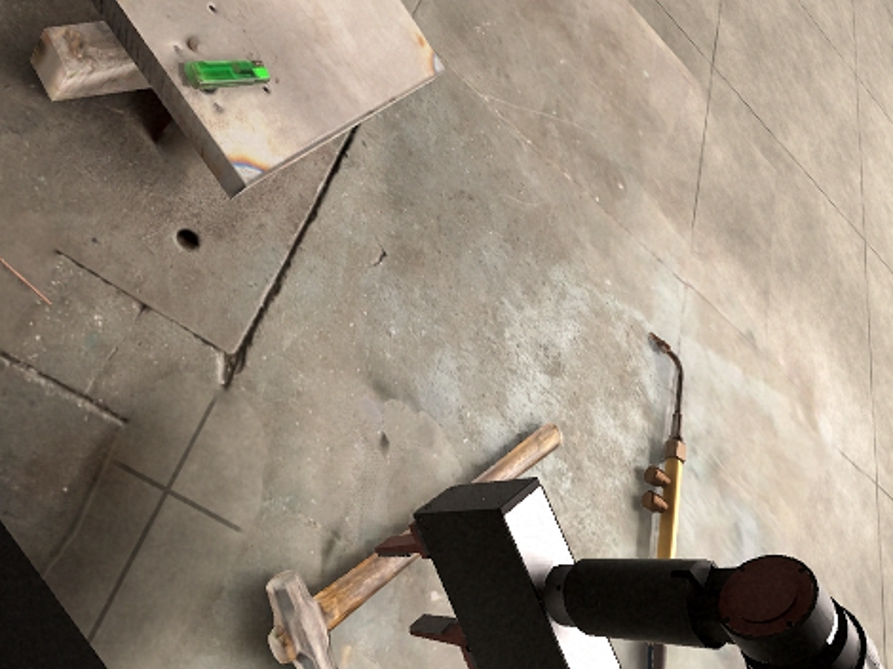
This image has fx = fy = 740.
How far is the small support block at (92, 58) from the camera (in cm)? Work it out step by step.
True span ≈ 7.6 cm
Opposite edges: (34, 66), (127, 54)
Span in the image = √((127 − 34)² + (66 − 54)²) = 94 px
Depth = focal length × true span ÷ span in the image = 740 × 7.6 ÷ 94 = 59.8 cm
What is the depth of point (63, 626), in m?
0.229
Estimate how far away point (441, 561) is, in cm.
51.2
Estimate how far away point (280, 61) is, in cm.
69.2
